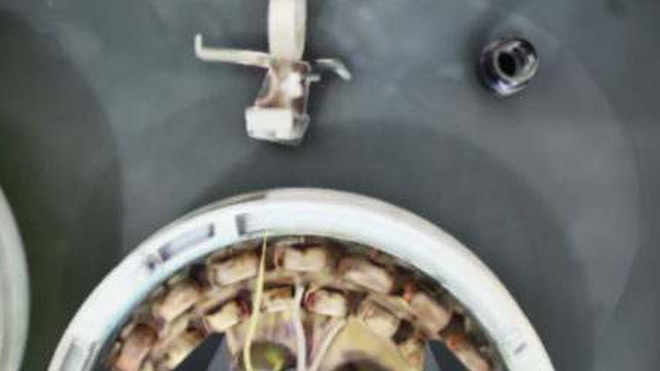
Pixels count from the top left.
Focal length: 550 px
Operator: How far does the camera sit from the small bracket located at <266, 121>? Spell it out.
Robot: two hundred twenty-five millimetres
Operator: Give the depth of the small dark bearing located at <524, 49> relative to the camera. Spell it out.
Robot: two hundred thirty-three millimetres
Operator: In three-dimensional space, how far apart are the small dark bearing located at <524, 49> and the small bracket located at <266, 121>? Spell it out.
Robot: one hundred thirteen millimetres
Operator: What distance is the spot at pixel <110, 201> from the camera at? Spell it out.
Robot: two hundred fifty-two millimetres
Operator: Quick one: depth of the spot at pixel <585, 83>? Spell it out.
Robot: two hundred fifty millimetres
